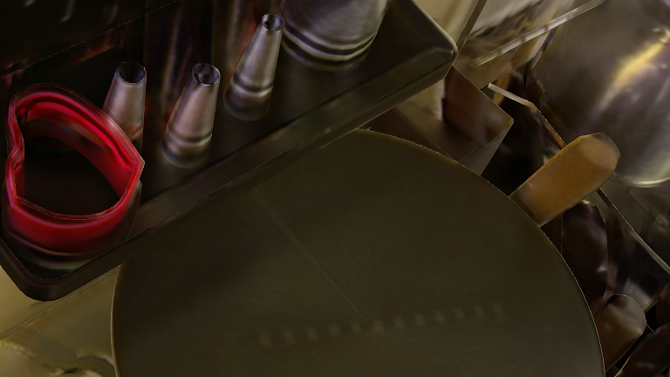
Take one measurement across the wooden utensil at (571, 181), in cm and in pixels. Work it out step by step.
Actual size ≈ 3.4 cm
Edge pixels: (551, 158), (585, 197)
Size in the image = √((585 - 551)² + (197 - 158)²) = 52 px
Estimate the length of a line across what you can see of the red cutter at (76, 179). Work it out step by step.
Actual size ≈ 5.2 cm
Edge pixels: (5, 175), (141, 183)
Size in the image = √((141 - 5)² + (183 - 175)²) = 136 px
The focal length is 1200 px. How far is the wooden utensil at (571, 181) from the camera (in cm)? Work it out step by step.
Depth = focal length × actual size / size in the image = 1200 × 3.4 / 52 = 78.5 cm
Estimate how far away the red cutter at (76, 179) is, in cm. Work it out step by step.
Depth = focal length × actual size / size in the image = 1200 × 5.2 / 136 = 45.9 cm
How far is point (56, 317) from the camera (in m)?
0.798
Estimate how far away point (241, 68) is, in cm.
52.4
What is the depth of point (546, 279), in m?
0.759
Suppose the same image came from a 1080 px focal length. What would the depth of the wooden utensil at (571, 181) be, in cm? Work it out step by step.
Depth = focal length × actual size / size in the image = 1080 × 3.4 / 52 = 70.6 cm
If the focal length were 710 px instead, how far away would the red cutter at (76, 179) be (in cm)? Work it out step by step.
Depth = focal length × actual size / size in the image = 710 × 5.2 / 136 = 27.1 cm
